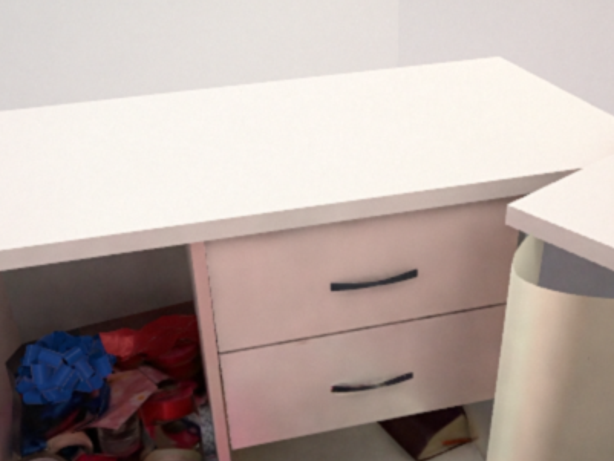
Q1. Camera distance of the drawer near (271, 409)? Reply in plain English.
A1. Around 0.950 meters.

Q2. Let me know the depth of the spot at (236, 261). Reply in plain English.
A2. Roughly 0.825 meters.

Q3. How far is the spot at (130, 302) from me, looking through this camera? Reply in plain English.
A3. About 1.336 meters.

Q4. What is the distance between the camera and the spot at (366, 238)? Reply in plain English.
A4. Close to 0.852 meters.

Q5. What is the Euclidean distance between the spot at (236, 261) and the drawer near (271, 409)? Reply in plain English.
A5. Somewhere around 0.247 meters.

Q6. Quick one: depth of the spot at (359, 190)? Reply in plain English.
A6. That's 0.826 meters.

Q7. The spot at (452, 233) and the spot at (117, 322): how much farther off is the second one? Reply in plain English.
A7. That's about 0.422 meters.

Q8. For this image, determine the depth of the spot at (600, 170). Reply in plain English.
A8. 0.830 meters.

